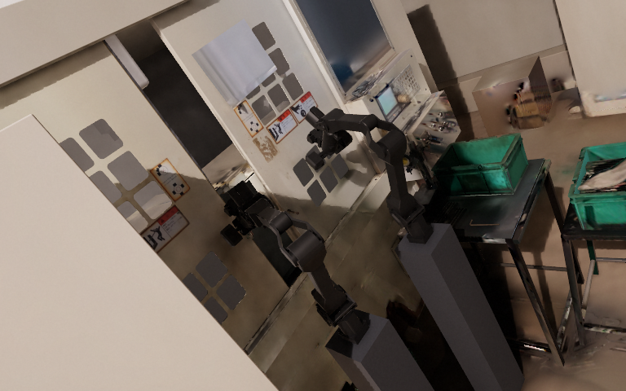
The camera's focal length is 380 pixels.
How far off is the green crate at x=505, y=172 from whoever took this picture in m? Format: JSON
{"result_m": 1.38}
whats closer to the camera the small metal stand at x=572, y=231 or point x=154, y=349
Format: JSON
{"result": "point x=154, y=349"}
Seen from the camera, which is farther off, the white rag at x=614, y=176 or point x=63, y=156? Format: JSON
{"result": "white rag at x=614, y=176"}
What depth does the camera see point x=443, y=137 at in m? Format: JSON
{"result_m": 1.90}
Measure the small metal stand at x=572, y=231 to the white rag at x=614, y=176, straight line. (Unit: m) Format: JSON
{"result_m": 0.22}
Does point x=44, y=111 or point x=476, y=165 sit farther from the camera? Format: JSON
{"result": "point x=476, y=165"}
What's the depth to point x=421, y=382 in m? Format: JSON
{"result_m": 1.13}
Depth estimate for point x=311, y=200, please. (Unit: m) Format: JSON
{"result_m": 1.52}
